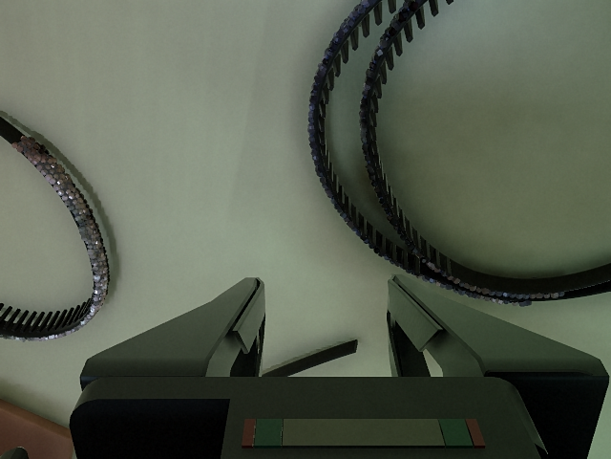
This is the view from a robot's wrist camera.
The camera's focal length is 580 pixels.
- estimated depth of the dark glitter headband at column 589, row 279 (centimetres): 22
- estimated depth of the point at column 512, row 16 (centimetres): 18
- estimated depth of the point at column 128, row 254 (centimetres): 28
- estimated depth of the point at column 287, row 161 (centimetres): 23
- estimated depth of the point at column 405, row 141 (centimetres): 21
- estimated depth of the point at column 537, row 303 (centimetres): 24
